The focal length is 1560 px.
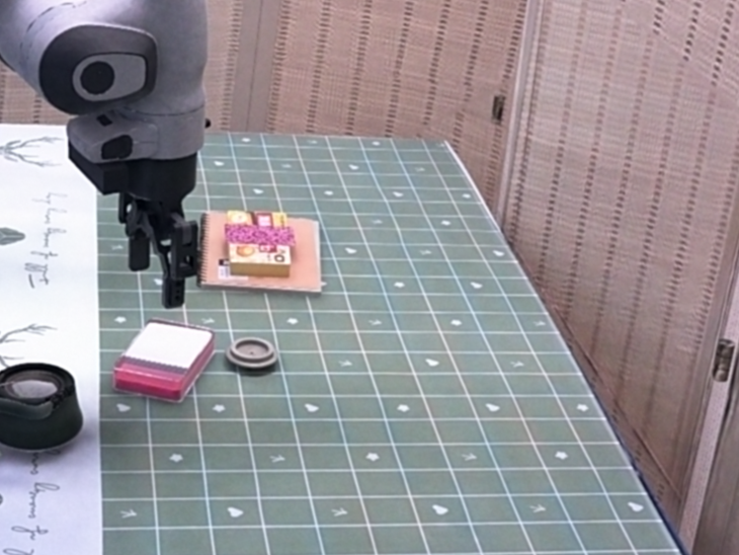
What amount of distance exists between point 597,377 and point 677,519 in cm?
21.4

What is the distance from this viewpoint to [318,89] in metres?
2.637

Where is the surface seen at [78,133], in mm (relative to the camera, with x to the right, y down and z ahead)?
(-277, -137, 1479)

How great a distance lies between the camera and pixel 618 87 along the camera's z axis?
1955mm

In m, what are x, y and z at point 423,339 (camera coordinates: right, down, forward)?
(0.064, 0.073, 1.834)

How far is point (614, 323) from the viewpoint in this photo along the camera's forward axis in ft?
6.709

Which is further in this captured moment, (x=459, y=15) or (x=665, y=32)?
(x=459, y=15)

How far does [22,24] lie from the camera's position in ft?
4.690

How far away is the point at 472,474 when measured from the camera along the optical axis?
158.4 cm

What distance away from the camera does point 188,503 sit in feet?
4.886

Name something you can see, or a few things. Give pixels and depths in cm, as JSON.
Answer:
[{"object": "round kettle lid", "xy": [243, 348], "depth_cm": 174.7}, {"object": "dark green kettle", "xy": [17, 425], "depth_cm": 151.1}, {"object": "pink patterned packet", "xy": [263, 232], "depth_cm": 198.6}]

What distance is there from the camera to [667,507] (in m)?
2.034

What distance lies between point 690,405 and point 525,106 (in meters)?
0.455

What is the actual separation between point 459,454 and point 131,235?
0.409 m

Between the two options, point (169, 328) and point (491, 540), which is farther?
point (169, 328)

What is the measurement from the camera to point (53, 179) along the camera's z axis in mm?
2150

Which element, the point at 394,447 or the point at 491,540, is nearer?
the point at 491,540

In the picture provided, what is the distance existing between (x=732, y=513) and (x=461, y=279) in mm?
585
